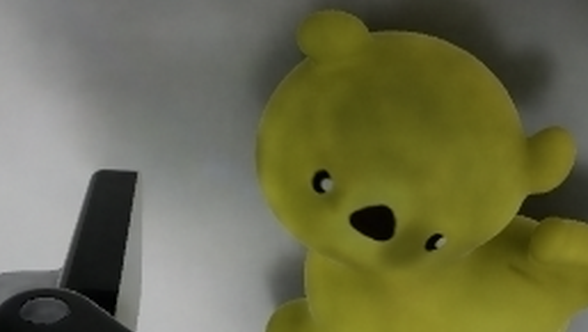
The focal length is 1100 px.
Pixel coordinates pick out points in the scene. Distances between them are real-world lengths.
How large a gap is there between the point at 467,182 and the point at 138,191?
59 mm

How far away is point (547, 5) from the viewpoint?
205mm

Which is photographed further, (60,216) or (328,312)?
(60,216)

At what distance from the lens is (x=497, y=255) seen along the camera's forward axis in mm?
209

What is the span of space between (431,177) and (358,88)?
1.9 cm

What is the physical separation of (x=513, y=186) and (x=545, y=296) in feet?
0.099

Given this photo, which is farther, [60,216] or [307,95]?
[60,216]

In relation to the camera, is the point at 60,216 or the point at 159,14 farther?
the point at 60,216

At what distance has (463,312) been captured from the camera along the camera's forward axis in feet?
0.675

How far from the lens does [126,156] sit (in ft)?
0.726

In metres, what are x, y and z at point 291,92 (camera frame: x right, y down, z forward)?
(0.000, -0.012, 0.189)

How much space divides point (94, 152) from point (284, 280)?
0.172ft

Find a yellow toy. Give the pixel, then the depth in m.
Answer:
(401, 269), 0.195 m

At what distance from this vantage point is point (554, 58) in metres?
0.212

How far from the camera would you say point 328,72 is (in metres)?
0.185

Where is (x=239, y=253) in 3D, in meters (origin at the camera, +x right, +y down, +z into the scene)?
(-0.012, 0.019, 0.238)

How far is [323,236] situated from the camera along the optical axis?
19.0 centimetres

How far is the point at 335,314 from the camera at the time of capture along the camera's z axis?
207 mm
